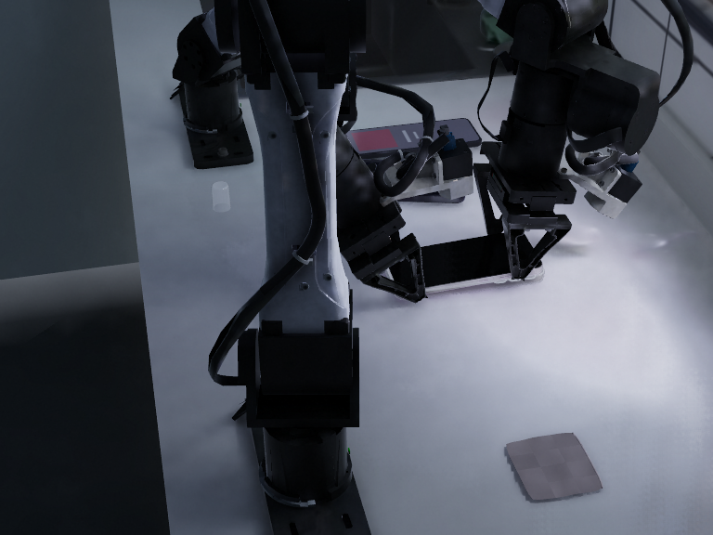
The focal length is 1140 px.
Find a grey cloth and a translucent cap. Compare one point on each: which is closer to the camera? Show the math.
Grey cloth: pixel (560, 456), depth ≈ 90.5 cm
Translucent cap: pixel (223, 191), depth ≈ 121.2 cm
Comparison: 90.5 < 121.2
Closer to the camera: grey cloth
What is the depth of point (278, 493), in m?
0.855
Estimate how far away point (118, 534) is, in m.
1.977
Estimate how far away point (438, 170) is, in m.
1.030
